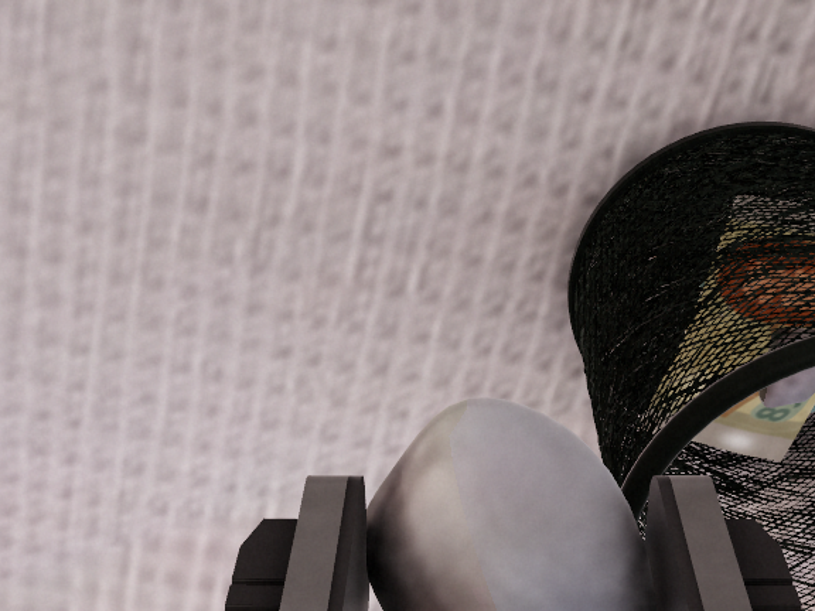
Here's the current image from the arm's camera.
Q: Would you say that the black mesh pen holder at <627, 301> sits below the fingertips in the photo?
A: No.
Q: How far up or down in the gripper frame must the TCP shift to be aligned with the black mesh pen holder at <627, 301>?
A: It's 1.7 centimetres down in the gripper's frame.
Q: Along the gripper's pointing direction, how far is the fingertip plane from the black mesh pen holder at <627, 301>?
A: Looks like 9.5 centimetres.
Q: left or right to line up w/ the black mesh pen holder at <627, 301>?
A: Hmm, right.
